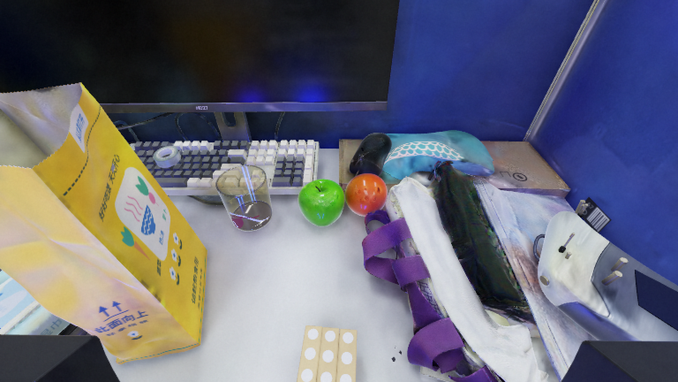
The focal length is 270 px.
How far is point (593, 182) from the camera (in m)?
0.466
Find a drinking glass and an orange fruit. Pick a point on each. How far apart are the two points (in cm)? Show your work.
Drinking glass: at (252, 194), depth ~ 42.3 cm
Orange fruit: at (365, 201), depth ~ 44.8 cm
Difference across the image ~ 17.8 cm
Depth difference = 44.8 - 42.3 = 2.5 cm
Distance = sqrt(difference across the image**2 + depth difference**2) = sqrt(17.8**2 + 2.5**2) = 18.0 cm
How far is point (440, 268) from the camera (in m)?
0.355
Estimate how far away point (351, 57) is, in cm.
40.1
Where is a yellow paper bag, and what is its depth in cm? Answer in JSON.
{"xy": [94, 276], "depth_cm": 23.1}
